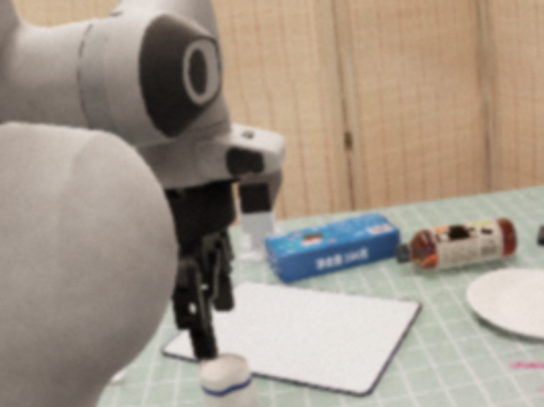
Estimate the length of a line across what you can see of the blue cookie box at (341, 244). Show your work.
Actual size ≈ 21.8 cm
Edge pixels: (267, 263), (399, 230)
Apparent size = sqrt((399 - 267)^2 + (263 - 230)^2) = 136 px
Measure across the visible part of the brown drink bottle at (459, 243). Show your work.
Actual size ≈ 17.2 cm
Edge pixels: (409, 252), (517, 234)
Apparent size = sqrt((517 - 409)^2 + (252 - 234)^2) = 109 px
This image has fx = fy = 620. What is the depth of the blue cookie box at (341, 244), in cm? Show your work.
Depth = focal length * actual size / apparent size = 620 * 21.8 / 136 = 99.4 cm
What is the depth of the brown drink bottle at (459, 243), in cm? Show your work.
Depth = focal length * actual size / apparent size = 620 * 17.2 / 109 = 97.8 cm
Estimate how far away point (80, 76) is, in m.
0.38
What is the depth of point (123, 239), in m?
0.20
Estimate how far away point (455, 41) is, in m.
1.48
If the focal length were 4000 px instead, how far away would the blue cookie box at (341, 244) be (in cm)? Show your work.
Depth = focal length * actual size / apparent size = 4000 * 21.8 / 136 = 641.2 cm
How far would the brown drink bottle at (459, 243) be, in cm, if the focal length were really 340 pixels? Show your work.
Depth = focal length * actual size / apparent size = 340 * 17.2 / 109 = 53.7 cm
